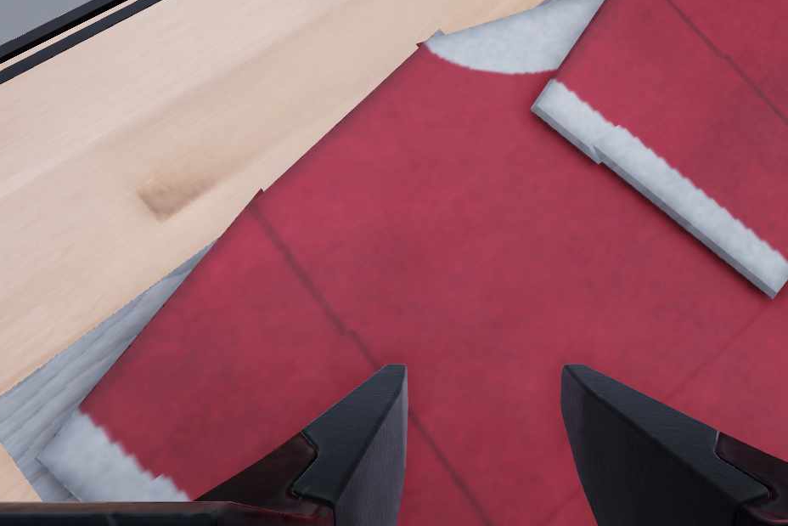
Prompt: Please estimate the fingertips' distance from point (619, 233). Measure in mm.
Response: ~82 mm

Prompt: Please estimate the fingertips' distance from point (154, 245). Measure in mm.
Response: ~171 mm

Prompt: Please estimate the fingertips' distance from point (516, 58). Measure in mm.
Response: ~118 mm

